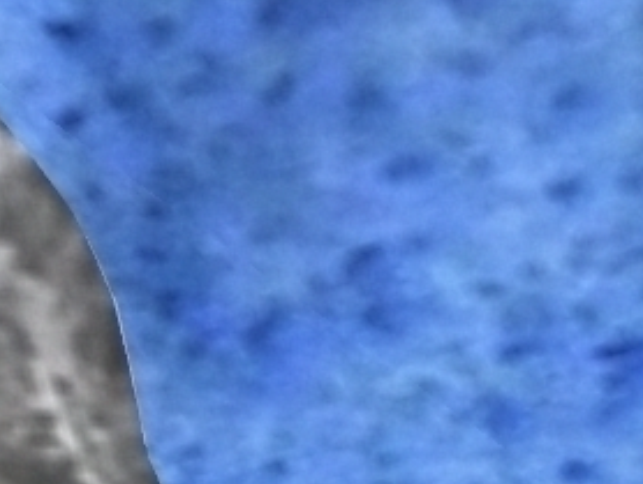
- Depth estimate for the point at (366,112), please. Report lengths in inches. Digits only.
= 5.4
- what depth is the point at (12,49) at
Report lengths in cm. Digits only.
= 13.7
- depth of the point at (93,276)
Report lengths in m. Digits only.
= 0.185
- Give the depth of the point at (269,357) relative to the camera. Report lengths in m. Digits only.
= 0.156
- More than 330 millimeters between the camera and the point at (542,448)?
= no
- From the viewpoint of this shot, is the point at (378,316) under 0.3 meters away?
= yes
